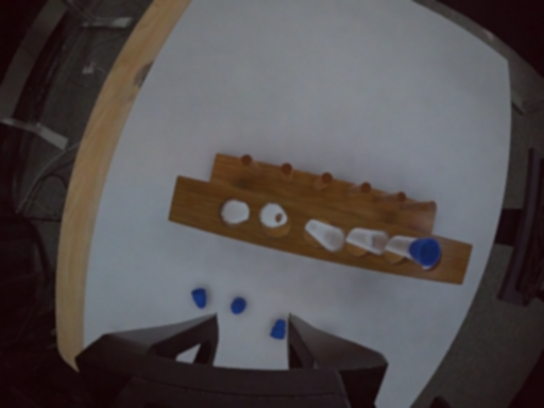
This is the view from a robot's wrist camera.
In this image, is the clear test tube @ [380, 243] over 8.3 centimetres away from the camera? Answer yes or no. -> Yes
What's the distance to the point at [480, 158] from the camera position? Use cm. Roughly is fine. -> 22 centimetres
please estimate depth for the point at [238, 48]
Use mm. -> 250 millimetres
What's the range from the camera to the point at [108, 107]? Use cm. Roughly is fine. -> 29 centimetres
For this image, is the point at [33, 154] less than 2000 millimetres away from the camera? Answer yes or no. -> Yes
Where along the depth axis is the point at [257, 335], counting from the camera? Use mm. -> 244 millimetres
